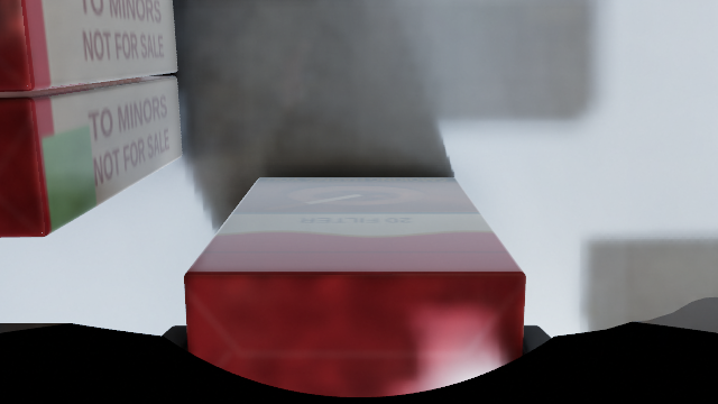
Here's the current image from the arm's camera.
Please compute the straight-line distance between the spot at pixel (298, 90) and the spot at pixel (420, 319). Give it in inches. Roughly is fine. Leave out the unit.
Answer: 4
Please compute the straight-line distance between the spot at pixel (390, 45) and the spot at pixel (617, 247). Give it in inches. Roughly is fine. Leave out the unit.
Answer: 3
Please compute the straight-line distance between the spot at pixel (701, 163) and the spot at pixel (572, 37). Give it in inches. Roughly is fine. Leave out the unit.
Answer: 2
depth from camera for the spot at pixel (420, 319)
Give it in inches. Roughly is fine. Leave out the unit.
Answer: 5
